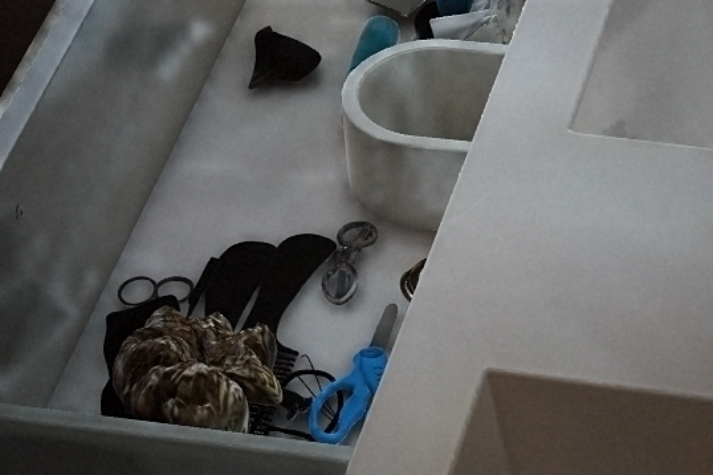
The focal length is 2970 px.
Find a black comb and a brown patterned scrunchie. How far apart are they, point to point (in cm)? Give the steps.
Black comb: pixel (221, 299), depth ≈ 191.4 cm
Brown patterned scrunchie: pixel (214, 382), depth ≈ 177.5 cm
Difference across the image ≈ 4.7 cm
Depth difference = 191.4 - 177.5 = 13.9 cm
Total distance = √(difference across the image² + depth difference²) = √(4.7² + 13.9²) = 14.7 cm
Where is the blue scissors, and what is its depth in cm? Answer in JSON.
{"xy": [367, 365], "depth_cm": 185.1}
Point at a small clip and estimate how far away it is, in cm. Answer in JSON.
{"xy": [345, 272], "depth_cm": 192.5}
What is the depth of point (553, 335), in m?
1.49
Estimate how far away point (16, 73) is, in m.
1.87
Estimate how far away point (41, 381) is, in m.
1.84
